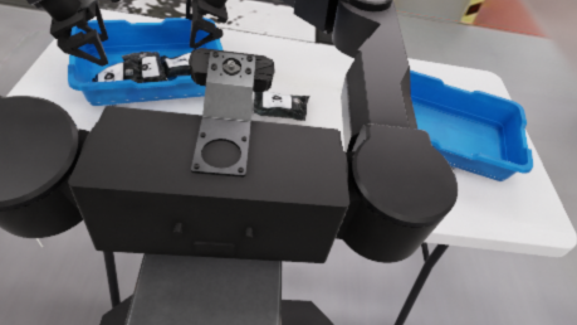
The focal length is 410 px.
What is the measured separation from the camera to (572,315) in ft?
5.009

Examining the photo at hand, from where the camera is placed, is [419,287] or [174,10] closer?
[419,287]

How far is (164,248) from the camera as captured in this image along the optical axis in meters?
0.460

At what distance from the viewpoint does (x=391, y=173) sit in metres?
0.442

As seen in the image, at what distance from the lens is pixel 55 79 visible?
2.994 feet

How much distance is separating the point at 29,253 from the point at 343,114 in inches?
51.62

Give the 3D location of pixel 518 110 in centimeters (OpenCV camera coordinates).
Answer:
(54.7, -12.5, 95.1)

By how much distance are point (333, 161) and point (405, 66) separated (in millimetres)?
231

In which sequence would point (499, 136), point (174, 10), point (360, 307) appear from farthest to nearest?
point (174, 10) > point (360, 307) > point (499, 136)

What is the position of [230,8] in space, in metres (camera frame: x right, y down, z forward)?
(-0.370, -0.993, 2.624)

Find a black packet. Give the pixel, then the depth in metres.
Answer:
(298, 103), 0.924 metres

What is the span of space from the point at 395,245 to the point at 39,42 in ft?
7.543

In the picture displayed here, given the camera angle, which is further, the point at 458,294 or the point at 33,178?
the point at 458,294

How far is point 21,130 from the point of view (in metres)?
0.410

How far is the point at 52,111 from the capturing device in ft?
1.386

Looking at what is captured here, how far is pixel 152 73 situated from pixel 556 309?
1.631 metres

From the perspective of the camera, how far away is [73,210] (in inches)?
17.87

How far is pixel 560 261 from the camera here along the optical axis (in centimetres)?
167.9
